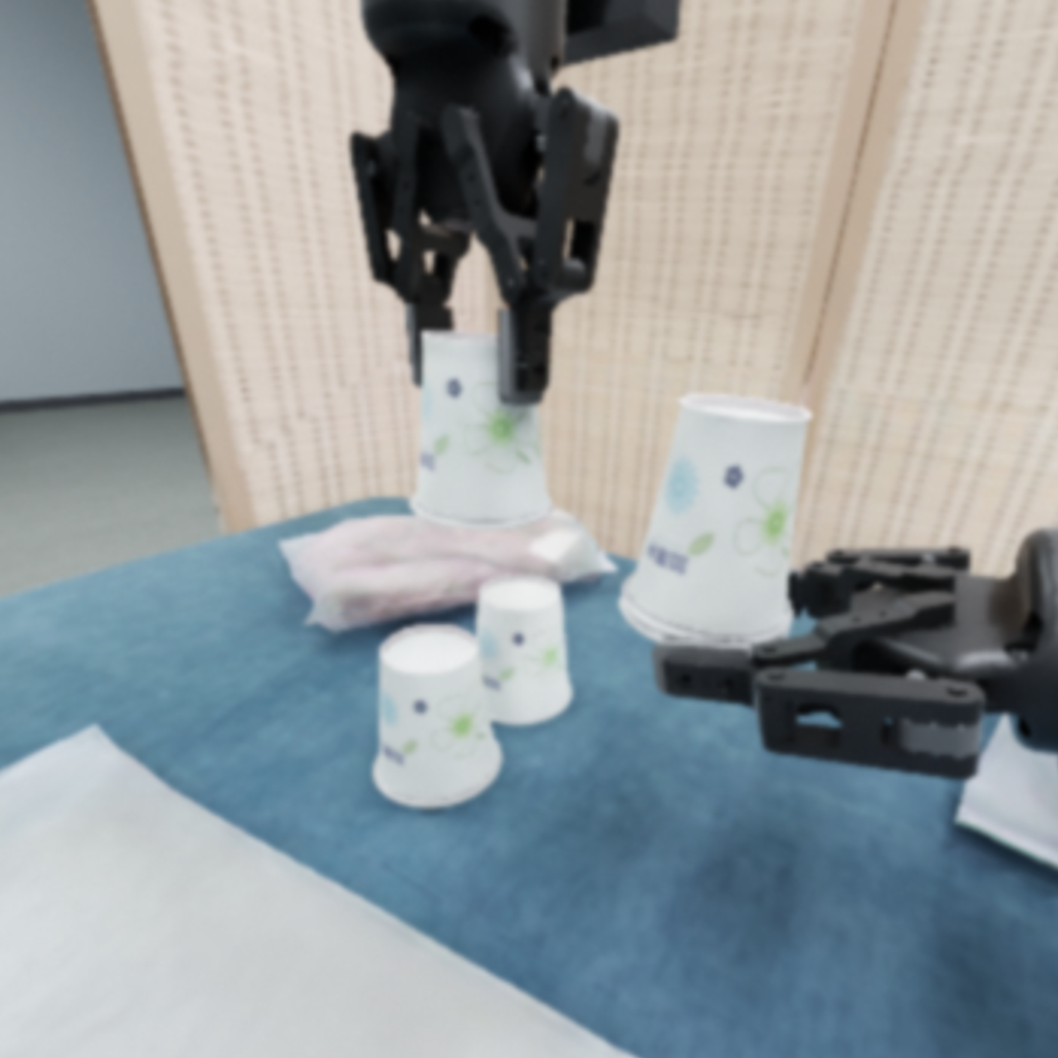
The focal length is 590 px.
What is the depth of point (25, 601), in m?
0.480
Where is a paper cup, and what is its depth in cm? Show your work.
Position in the image: (425, 723)
Edge pixels: (436, 624), (436, 805)
Size in pixels = 805 - 624 = 181 px
Real size ~ 10.0 cm
Depth = focal length * real size / size in pixels = 590 * 10.0 / 181 = 32.6 cm
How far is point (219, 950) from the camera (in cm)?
20.2
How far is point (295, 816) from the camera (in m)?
0.309
